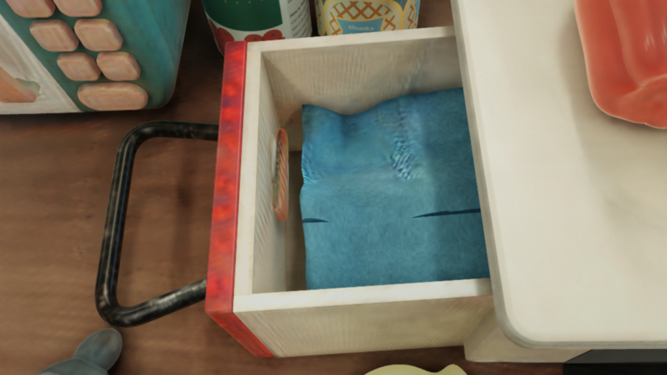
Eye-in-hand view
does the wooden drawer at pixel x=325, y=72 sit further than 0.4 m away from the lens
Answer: No
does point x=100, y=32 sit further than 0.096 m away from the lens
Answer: Yes
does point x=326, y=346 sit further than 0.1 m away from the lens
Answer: Yes
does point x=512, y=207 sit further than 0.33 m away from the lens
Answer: No
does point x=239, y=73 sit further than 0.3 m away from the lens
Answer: No
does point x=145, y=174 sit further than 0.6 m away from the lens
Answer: No
